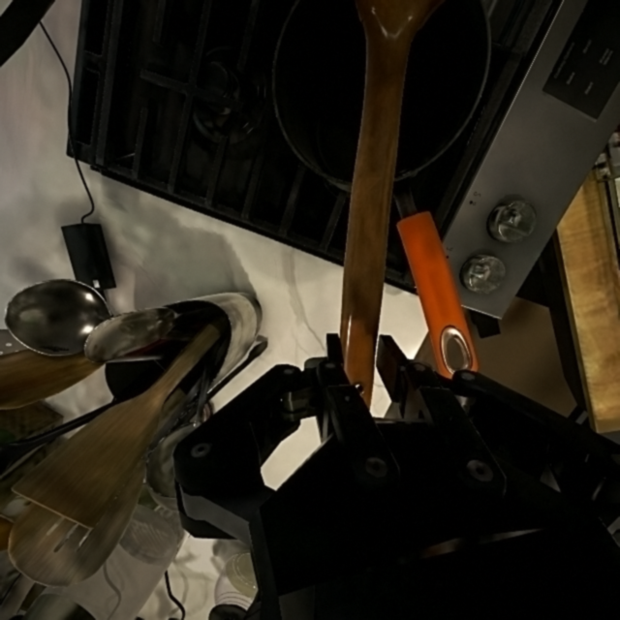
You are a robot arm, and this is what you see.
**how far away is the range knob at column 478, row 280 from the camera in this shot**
Around 35.8 cm.

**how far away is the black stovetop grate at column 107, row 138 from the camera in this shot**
Around 40.2 cm.

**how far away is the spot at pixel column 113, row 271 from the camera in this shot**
Around 48.9 cm.

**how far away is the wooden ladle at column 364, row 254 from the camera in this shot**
Around 14.1 cm.

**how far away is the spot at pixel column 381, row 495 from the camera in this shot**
Around 6.3 cm.

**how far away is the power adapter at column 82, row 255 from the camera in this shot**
Around 45.8 cm.

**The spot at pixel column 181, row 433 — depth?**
Around 26.1 cm.

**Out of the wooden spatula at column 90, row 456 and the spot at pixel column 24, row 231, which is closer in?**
The wooden spatula at column 90, row 456.

